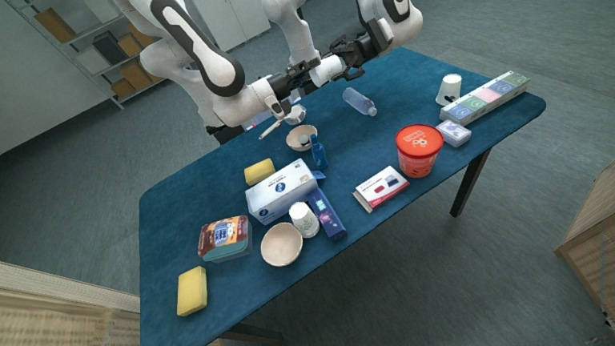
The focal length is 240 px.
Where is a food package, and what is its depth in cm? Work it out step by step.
Position in the image: (211, 232)
Edge pixels: (198, 242), (247, 223)
Apparent size = √((247 - 198)² + (242 - 223)²) = 53 px
Actual size ≈ 16.2 cm
Depth = focal length · actual size / apparent size = 240 · 16.2 / 53 = 73.4 cm
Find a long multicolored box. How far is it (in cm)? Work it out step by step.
Position in the image: (460, 109)
Edge pixels: (449, 119), (524, 76)
Apparent size = √((524 - 449)² + (119 - 76)²) = 86 px
Actual size ≈ 28.3 cm
Depth = focal length · actual size / apparent size = 240 · 28.3 / 86 = 79.0 cm
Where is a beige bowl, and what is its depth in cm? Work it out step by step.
Position in the image: (273, 251)
Edge pixels: (281, 222), (281, 265)
Apparent size = 265 - 222 = 43 px
Actual size ≈ 11.6 cm
Depth = focal length · actual size / apparent size = 240 · 11.6 / 43 = 64.7 cm
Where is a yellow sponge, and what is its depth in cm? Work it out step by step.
Position in the image: (190, 283)
Edge pixels: (177, 291), (207, 291)
Apparent size = 207 - 177 = 30 px
Actual size ≈ 8.3 cm
Depth = focal length · actual size / apparent size = 240 · 8.3 / 30 = 66.4 cm
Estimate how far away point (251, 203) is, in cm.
70.3
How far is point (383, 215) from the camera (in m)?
0.662
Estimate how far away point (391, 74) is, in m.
1.044
